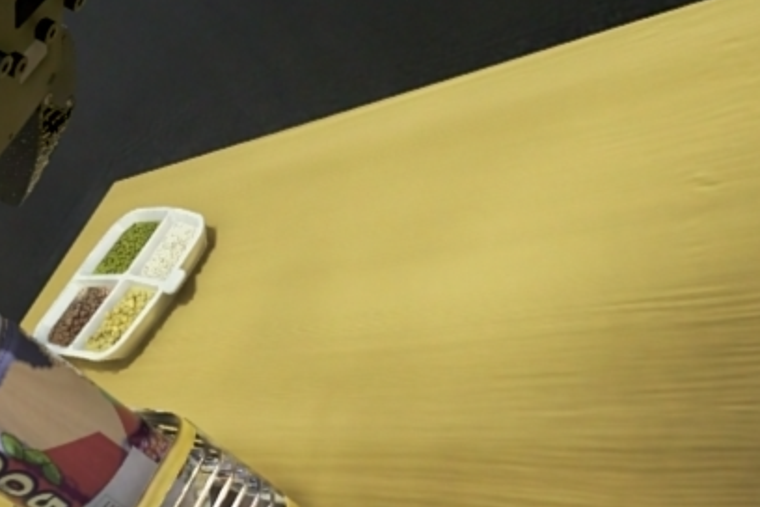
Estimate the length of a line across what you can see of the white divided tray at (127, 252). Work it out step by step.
Physical size ≈ 16.0 cm
Edge pixels: (72, 355), (182, 209)
Apparent size = √((182 − 72)² + (355 − 209)²) = 183 px
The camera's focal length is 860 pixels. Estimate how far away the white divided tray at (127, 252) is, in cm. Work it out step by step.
Depth = focal length × physical size / apparent size = 860 × 16.0 / 183 = 75.2 cm
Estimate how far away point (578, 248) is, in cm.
49.0
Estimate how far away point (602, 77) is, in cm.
58.8
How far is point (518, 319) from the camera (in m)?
0.48
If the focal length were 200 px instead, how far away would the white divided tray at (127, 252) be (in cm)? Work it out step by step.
Depth = focal length × physical size / apparent size = 200 × 16.0 / 183 = 17.5 cm
